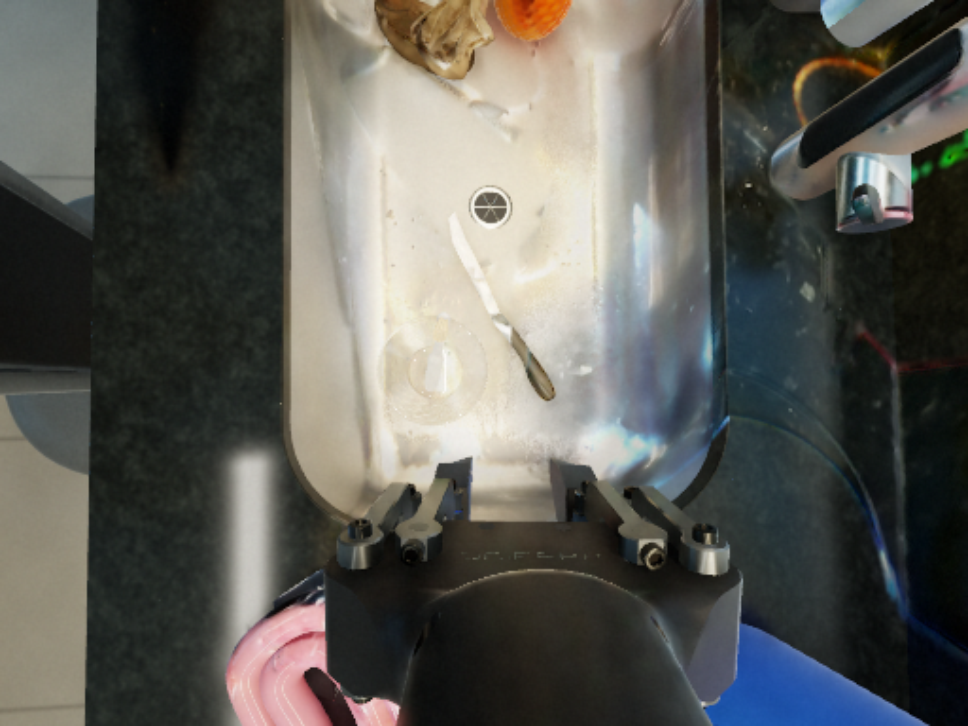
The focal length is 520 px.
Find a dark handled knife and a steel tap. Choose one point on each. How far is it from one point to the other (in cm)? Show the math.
Dark handled knife: at (534, 367), depth: about 52.4 cm
Steel tap: at (878, 155), depth: about 32.7 cm
Difference in the image plane: about 23.9 cm
Depth difference = 52.4 - 32.7 = 19.7 cm
Total distance = sqrt(difference in the image plane^2 + depth difference^2) = sqrt(23.9^2 + 19.7^2) = 31.0 cm
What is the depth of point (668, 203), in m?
0.492
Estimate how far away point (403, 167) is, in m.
0.532
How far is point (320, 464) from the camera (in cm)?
43.5
